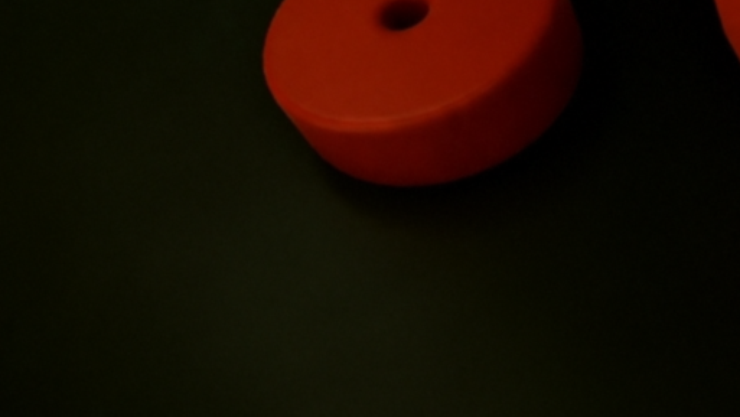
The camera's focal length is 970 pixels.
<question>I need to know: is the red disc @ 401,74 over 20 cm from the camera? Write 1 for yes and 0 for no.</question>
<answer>0</answer>
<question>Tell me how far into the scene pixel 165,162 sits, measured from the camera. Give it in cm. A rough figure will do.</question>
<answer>Estimated at 13 cm.</answer>
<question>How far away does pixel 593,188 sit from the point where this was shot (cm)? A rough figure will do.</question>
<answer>Its depth is about 10 cm.</answer>
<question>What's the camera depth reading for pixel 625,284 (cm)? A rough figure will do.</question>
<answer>It's roughly 10 cm from the lens.</answer>
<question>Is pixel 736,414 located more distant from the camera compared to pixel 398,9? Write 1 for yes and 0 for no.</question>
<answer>0</answer>
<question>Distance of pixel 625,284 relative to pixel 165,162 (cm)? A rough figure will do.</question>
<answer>6 cm</answer>
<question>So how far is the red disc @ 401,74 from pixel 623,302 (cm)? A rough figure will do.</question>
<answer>Roughly 3 cm.</answer>
